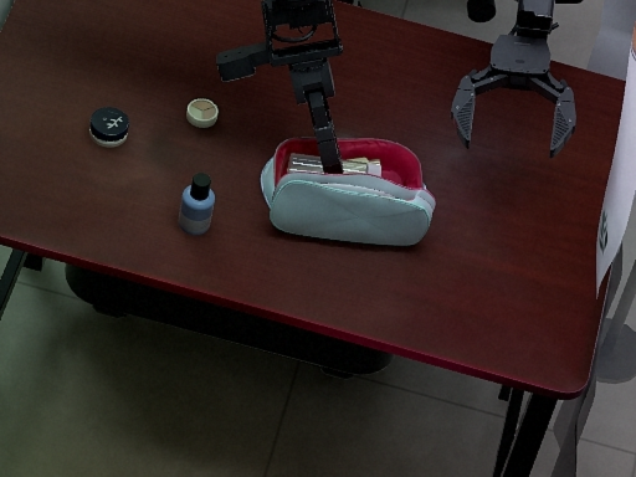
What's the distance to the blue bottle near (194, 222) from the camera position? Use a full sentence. Relative to the camera, the blue bottle near (194, 222) sits at a depth of 358 centimeters.
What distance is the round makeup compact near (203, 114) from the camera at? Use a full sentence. The distance between the camera and the round makeup compact near (203, 114) comes out to 373 centimeters.
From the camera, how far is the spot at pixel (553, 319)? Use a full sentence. The distance between the lens and the spot at pixel (553, 319) is 360 centimeters.
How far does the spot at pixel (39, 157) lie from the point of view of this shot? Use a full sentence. The camera is separated from the spot at pixel (39, 157) by 365 centimeters.
